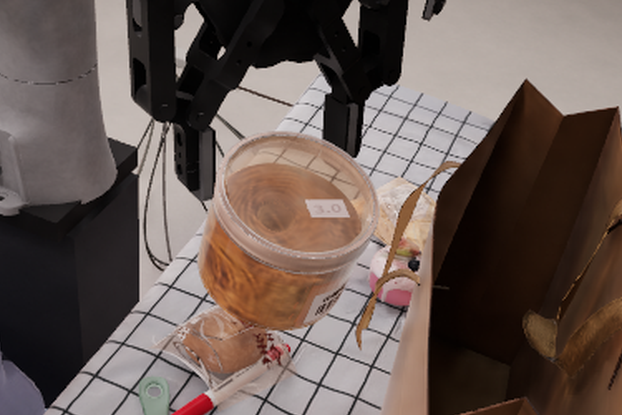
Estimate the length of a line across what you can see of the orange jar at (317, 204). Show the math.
True size ~ 7.7 cm
Opposite edges: (228, 159), (367, 229)
Apparent size = sqrt((367 - 228)**2 + (229 - 159)**2) = 156 px
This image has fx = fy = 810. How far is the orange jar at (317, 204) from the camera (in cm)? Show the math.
Distance = focal length * true size / apparent size = 810 * 7.7 / 156 = 40.0 cm
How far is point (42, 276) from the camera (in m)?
0.944
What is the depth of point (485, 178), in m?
0.719
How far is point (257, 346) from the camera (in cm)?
74.6
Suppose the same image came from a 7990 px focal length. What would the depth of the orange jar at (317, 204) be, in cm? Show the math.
Distance = focal length * true size / apparent size = 7990 * 7.7 / 156 = 394.4 cm
